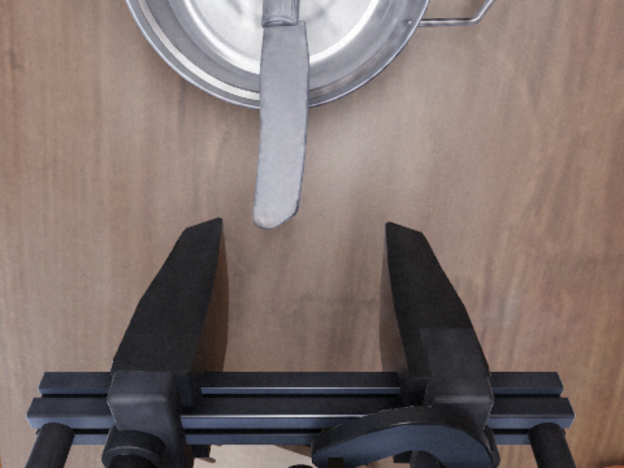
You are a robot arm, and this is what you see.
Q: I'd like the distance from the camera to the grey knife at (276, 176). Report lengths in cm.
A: Around 18 cm
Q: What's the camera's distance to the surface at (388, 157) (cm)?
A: Around 22 cm
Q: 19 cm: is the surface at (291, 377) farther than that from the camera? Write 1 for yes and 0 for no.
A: 0
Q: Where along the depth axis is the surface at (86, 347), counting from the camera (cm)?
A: Around 25 cm
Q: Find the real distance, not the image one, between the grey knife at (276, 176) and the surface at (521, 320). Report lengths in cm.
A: Around 13 cm
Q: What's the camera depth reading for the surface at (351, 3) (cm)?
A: Around 20 cm
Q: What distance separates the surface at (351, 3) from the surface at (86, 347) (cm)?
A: Around 18 cm
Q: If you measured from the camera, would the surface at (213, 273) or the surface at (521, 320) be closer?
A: The surface at (213, 273)
